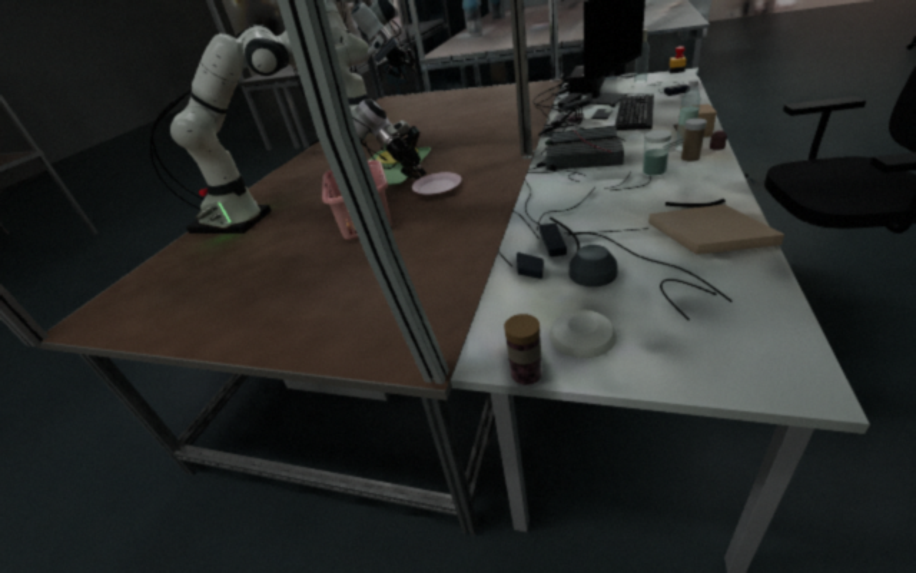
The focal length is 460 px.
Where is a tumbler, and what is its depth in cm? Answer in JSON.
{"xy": [660, 156], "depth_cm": 145.7}
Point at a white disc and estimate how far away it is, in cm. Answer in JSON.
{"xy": [584, 335], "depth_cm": 91.6}
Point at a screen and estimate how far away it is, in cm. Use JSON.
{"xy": [614, 42], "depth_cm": 208.0}
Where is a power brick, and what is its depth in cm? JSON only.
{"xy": [550, 241], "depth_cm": 123.2}
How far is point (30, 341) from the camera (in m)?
1.232
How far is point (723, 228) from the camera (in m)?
1.142
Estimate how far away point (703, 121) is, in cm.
148.5
